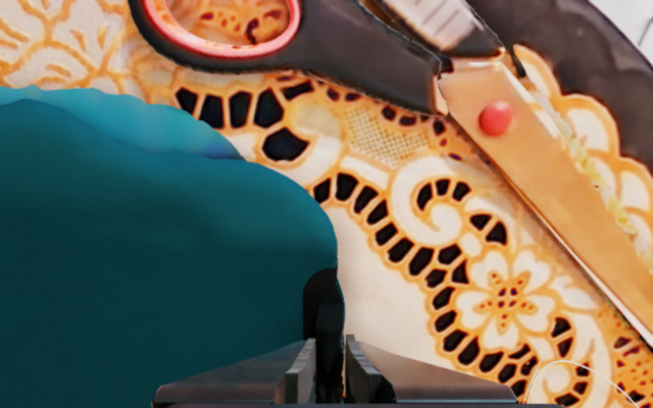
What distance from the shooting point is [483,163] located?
0.593 feet

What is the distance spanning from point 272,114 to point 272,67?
0.068ft

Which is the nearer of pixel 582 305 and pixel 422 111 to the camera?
pixel 422 111

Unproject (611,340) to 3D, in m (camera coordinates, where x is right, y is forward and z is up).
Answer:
(0.101, 0.195, -0.048)

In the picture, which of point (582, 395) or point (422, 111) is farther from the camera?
point (582, 395)

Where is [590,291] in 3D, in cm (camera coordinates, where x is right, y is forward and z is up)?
(9.1, 19.1, -3.0)

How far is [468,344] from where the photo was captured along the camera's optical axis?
0.20m

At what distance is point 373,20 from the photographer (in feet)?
0.52

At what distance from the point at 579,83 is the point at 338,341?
0.11 meters

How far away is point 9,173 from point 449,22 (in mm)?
142

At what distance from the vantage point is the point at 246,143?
180 millimetres

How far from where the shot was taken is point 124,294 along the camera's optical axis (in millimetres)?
178

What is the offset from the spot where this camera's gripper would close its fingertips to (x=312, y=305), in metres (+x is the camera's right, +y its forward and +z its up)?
(-0.005, 0.001, 0.016)

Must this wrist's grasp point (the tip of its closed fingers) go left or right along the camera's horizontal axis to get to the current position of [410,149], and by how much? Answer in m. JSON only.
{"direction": "right", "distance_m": 0.026}

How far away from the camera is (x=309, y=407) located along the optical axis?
8.9 cm

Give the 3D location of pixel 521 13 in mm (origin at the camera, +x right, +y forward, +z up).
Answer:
(60, 171, 59)

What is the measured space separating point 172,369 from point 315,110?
0.10 m

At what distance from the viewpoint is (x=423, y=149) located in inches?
7.08

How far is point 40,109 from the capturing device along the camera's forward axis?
0.554 ft

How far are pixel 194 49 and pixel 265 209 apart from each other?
51mm

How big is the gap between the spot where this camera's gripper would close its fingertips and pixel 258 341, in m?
0.02

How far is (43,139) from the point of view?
0.17 m

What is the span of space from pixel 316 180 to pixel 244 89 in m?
0.04

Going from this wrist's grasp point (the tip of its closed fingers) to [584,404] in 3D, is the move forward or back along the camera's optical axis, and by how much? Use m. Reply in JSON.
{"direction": "forward", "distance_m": 0.031}

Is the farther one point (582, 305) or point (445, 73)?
point (582, 305)
